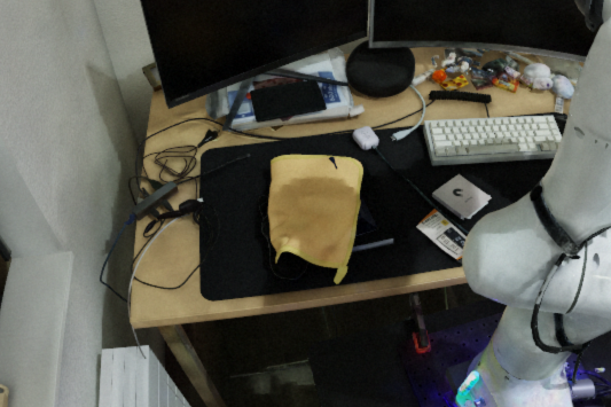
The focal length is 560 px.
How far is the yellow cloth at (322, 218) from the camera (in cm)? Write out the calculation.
Actual span ≈ 17.3 cm
Edge pixels: (268, 214), (356, 221)
Span in pixels = sqrt((356 - 268)^2 + (221 - 214)^2) = 88 px
Distance = focal length * actual span / span in pixels = 560 * 17.3 / 88 = 110.1 cm
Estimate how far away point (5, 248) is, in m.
0.966
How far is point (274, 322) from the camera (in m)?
1.792
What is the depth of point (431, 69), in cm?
146.3
